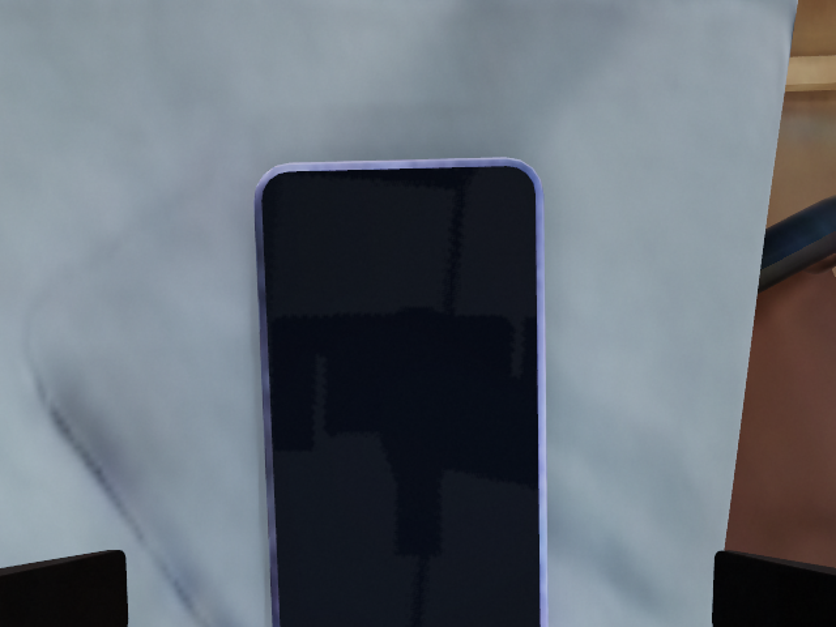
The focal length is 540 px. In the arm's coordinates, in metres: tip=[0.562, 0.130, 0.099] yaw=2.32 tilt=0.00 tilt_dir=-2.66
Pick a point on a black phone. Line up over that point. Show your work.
Black phone: pixel (372, 392)
Where the gripper would land: (419, 473)
Error right in the image ≈ -0.013 m
Error up in the image ≈ 0.023 m
Image right, in the arm's axes = (cos(yaw), sin(yaw)) = (cos(2.32), sin(2.32)) = (-0.681, 0.732)
Image up, in the arm's axes = (-sin(yaw), cos(yaw)) = (-0.732, -0.681)
Move = error right × image right + error up × image up = -0.013 × (-0.681, 0.732) + 0.023 × (-0.732, -0.681) = (-0.008, -0.025) m
Target = tip + move = (0.562, 0.130) + (-0.008, -0.025) = (0.554, 0.105) m
Distance to move = √((-0.008)² + (-0.025)²) = 0.026 m
Lined up to begin with (within 0.02 m)? 0.026 ≥ 0.02, so no
